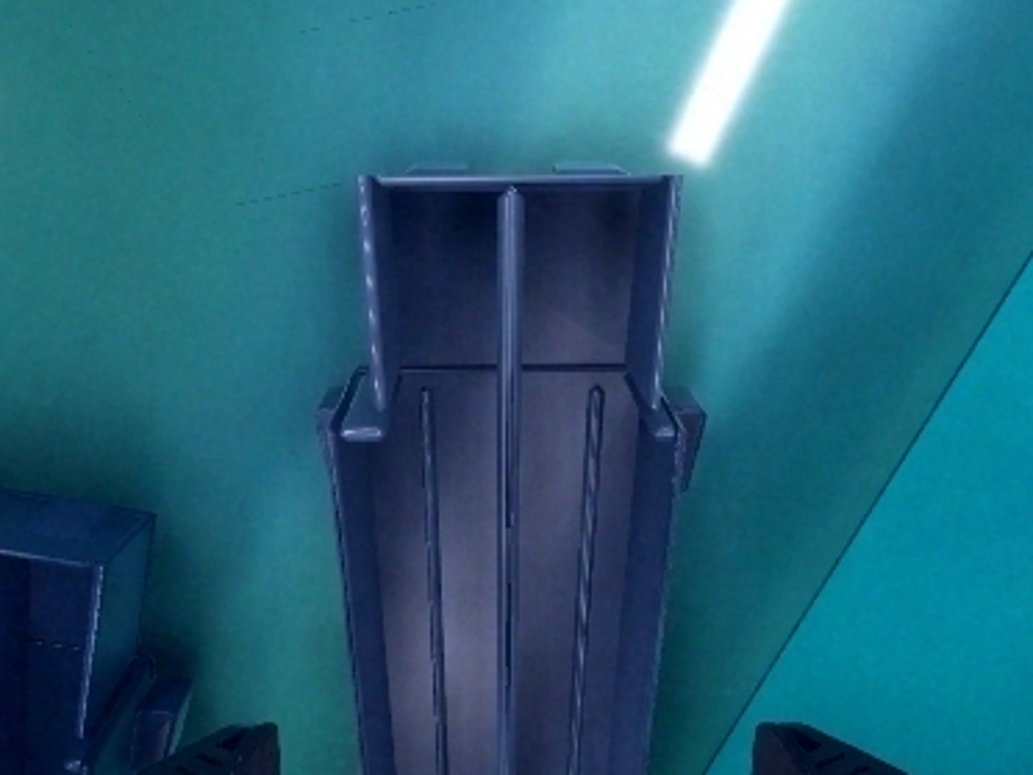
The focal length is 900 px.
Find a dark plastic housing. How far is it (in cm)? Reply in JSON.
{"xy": [462, 601], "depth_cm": 15.1}
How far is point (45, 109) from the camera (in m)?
0.126
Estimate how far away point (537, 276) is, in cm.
13.2
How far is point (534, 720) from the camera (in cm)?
16.0
